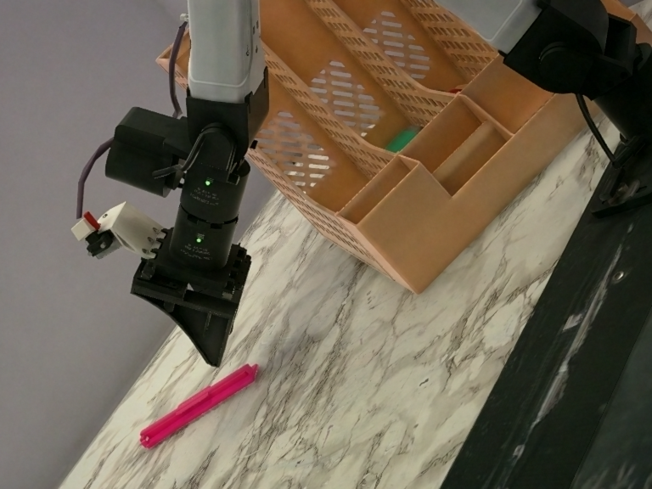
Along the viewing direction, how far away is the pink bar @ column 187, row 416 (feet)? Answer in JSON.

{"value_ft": 4.4}

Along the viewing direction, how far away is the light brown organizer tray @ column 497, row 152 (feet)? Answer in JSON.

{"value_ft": 3.8}

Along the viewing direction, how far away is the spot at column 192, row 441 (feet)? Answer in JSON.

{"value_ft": 4.2}

